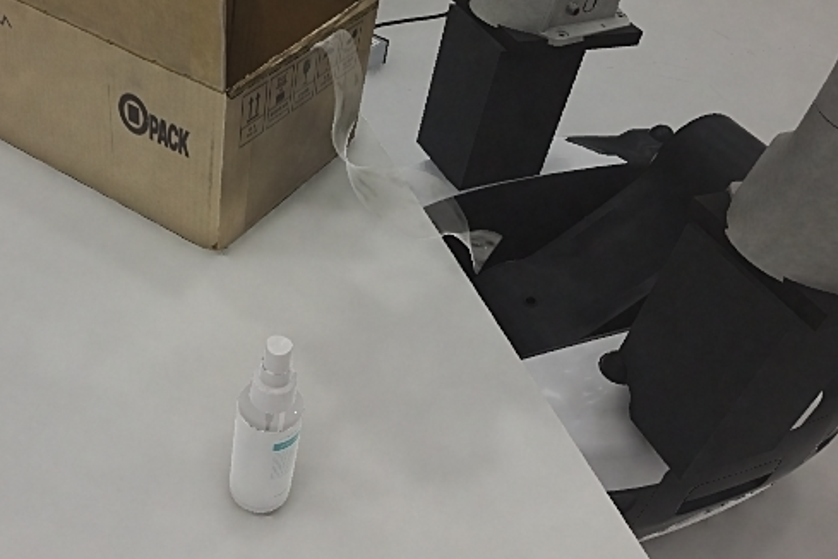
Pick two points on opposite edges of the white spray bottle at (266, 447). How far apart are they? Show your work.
Real size ≈ 3.8 cm
Opposite edges: (233, 442), (296, 452)
Apparent size = √((296 - 233)² + (452 - 442)²) = 64 px
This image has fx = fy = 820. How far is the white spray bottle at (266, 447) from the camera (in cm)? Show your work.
Depth = focal length · real size / apparent size = 820 · 3.8 / 64 = 48.7 cm
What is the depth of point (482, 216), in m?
1.230
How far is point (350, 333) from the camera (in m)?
0.649
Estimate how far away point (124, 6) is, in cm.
60.4
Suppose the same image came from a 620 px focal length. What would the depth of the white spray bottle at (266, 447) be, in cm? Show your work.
Depth = focal length · real size / apparent size = 620 · 3.8 / 64 = 36.8 cm
